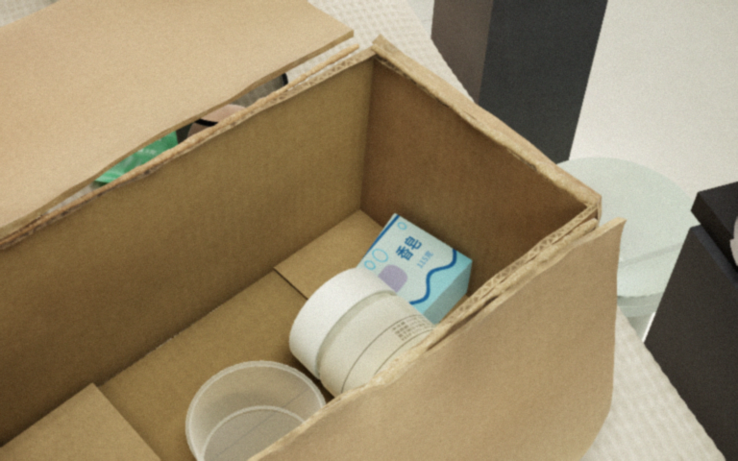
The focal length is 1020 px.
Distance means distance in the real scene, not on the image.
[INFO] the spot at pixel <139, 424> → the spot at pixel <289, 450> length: 22 cm
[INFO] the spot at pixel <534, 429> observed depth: 61 cm
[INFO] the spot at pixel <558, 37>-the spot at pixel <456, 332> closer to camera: The spot at pixel <456, 332>
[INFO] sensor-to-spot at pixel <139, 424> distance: 66 cm
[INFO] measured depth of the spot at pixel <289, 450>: 47 cm
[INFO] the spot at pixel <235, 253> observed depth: 70 cm
